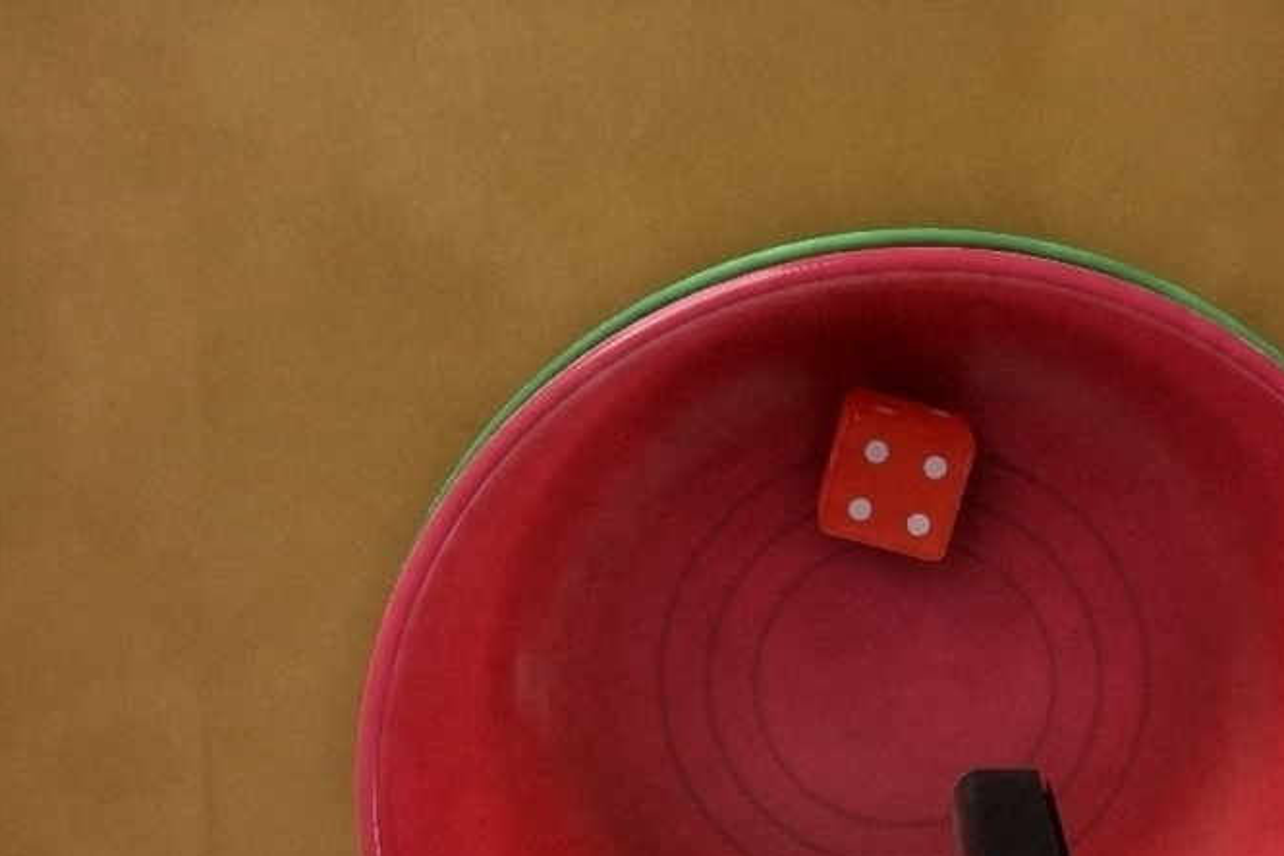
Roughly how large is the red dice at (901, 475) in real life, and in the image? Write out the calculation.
Physical size ~ 1.7 cm
Edge pixels: (828, 456), (963, 492)
Apparent size = sqrt((963 - 828)**2 + (492 - 456)**2) = 140 px
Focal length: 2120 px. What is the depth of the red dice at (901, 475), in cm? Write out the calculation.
Depth = focal length * physical size / apparent size = 2120 * 1.7 / 140 = 25.7 cm
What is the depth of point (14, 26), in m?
0.249
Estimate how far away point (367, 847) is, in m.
0.226
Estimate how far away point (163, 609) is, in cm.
27.1
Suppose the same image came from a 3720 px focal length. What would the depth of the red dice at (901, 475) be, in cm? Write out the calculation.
Depth = focal length * physical size / apparent size = 3720 * 1.7 / 140 = 45.2 cm
